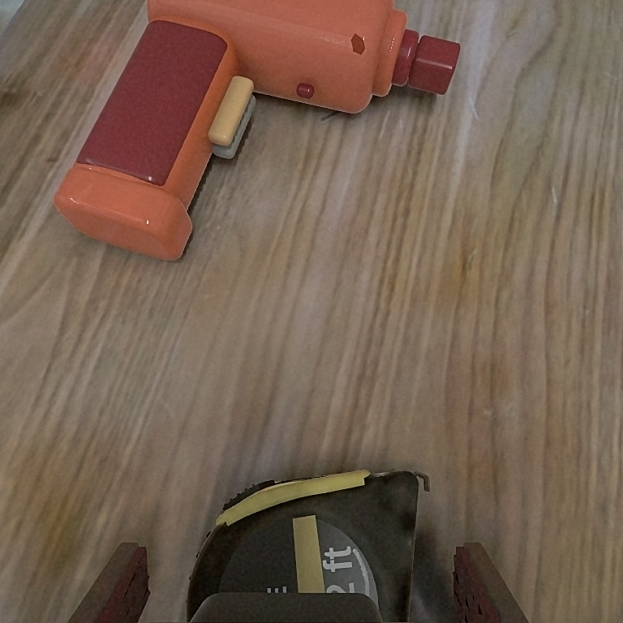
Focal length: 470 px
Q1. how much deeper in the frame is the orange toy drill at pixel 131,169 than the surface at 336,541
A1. 4.5 cm

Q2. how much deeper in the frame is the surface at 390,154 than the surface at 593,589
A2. 6.6 cm

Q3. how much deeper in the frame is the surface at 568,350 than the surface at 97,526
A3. 2.5 cm

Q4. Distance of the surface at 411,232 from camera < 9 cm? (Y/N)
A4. N

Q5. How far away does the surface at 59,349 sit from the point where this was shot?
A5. 18.7 cm

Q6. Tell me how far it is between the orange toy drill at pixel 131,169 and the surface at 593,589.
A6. 21.8 cm

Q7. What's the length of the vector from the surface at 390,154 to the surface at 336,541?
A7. 16.9 cm

